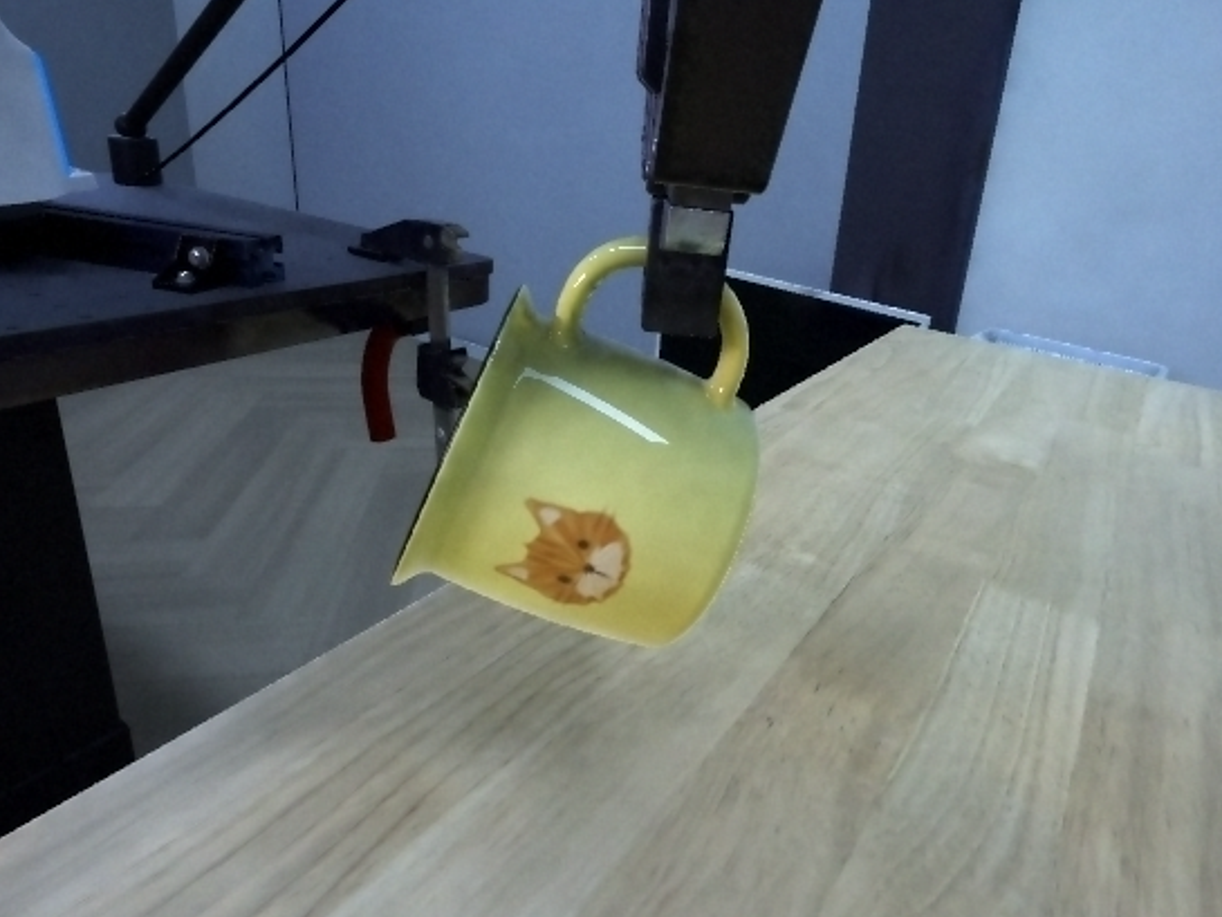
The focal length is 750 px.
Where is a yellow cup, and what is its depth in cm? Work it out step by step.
Location: (534, 519)
Edge pixels: (471, 389), (753, 513)
Span in the image = √((753 − 471)² + (513 − 389)²) = 308 px
Real span ≈ 8.4 cm
Distance from the camera = focal length × real span / span in the image = 750 × 8.4 / 308 = 20.5 cm
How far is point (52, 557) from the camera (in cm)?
44.9
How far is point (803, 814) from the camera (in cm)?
22.7
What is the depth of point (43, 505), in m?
0.439
